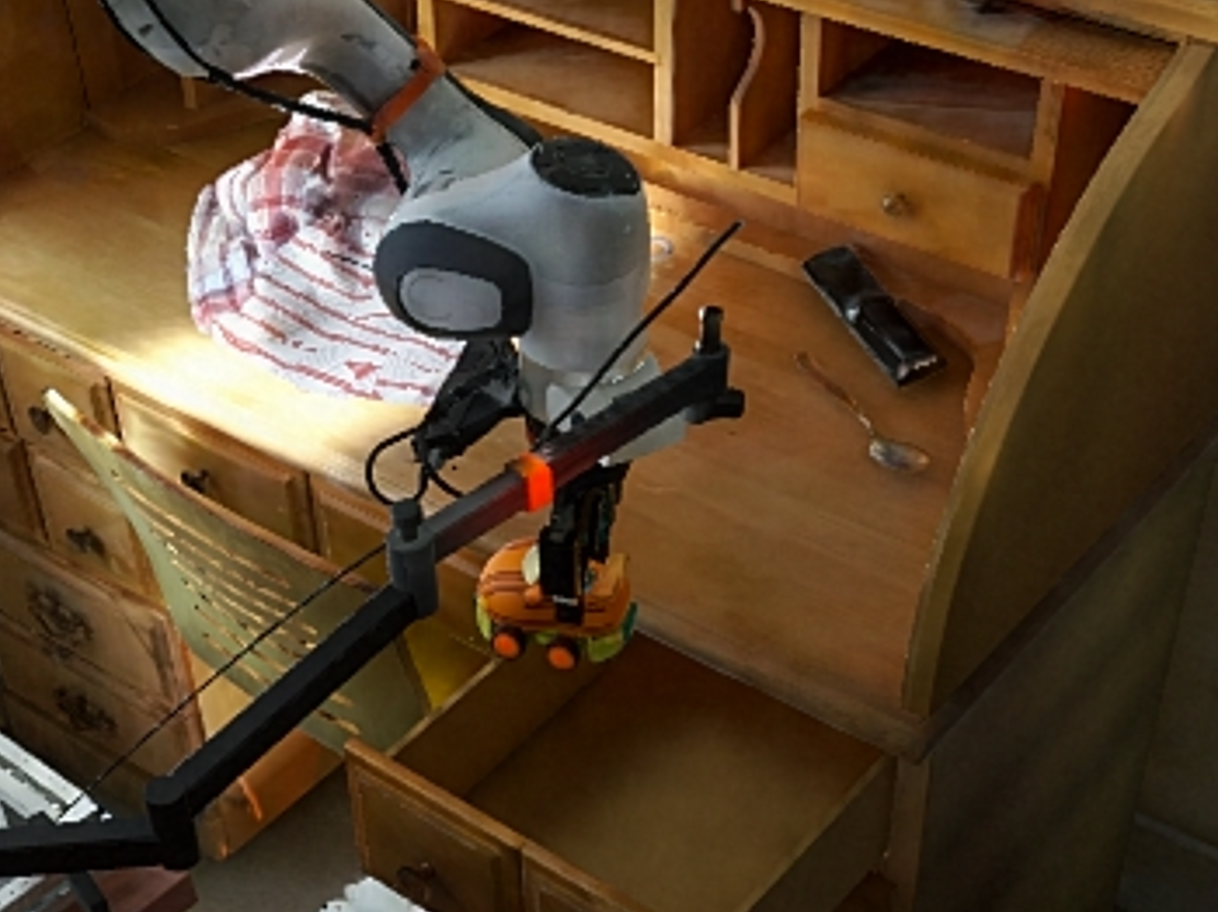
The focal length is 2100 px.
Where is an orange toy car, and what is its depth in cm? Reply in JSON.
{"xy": [513, 628], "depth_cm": 154.0}
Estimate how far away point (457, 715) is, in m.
1.678
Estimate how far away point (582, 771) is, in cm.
175.0
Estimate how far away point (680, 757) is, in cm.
175.3
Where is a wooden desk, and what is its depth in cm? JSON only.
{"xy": [986, 29], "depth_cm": 150.2}
